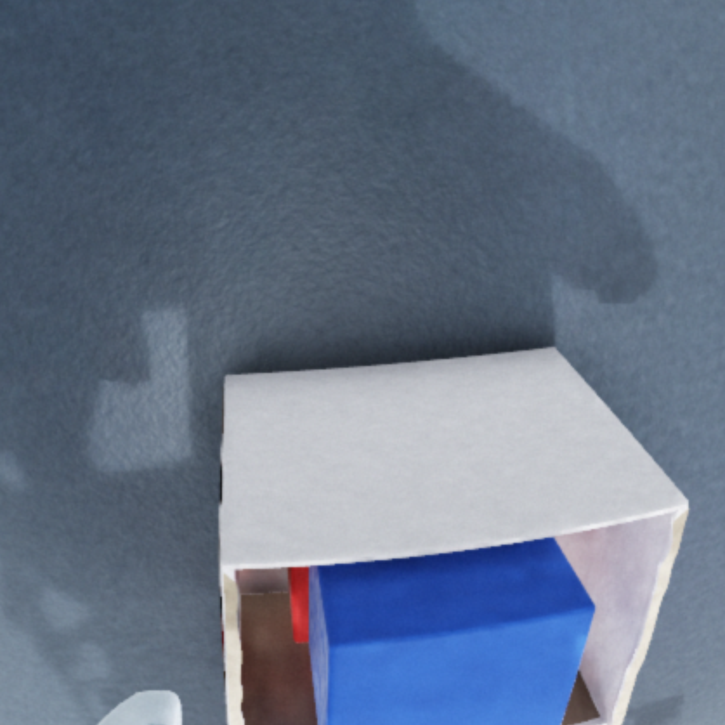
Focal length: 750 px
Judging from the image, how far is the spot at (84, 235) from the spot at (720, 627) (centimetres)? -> 18.2 cm.
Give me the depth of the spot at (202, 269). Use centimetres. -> 11.9 cm.
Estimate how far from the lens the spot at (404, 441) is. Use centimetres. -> 10.8 cm.
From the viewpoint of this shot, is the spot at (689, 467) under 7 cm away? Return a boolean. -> False
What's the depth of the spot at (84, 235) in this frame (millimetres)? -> 114 mm.
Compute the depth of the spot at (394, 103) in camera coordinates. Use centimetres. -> 11.3 cm.
